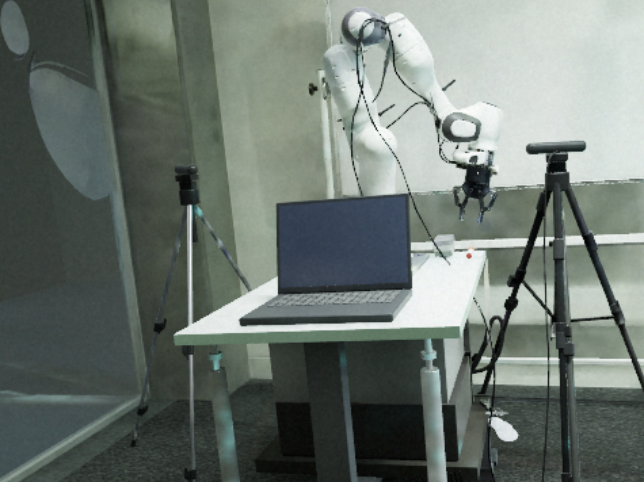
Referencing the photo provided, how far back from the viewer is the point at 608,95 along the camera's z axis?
2.315 metres

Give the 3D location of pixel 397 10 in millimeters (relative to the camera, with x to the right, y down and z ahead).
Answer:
(286, -863, 2537)

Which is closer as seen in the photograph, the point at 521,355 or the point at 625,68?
the point at 625,68

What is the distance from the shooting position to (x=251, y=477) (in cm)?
225.1

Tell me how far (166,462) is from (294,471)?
887mm

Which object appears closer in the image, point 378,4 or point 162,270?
point 378,4

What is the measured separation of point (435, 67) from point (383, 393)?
1.368 m

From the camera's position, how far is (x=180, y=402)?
3.048 m

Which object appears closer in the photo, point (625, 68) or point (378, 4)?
point (625, 68)

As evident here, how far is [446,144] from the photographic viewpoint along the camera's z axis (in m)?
2.523

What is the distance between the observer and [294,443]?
174.0 centimetres

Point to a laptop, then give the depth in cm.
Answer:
(331, 283), 158.0 cm

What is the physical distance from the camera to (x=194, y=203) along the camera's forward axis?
2.225 meters

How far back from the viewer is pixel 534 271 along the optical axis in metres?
2.774

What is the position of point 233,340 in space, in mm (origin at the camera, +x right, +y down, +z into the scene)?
(-180, 204, 1369)

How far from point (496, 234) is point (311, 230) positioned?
1.418 meters

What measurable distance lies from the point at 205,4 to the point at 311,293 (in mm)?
1931

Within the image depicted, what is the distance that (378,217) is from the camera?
1563mm
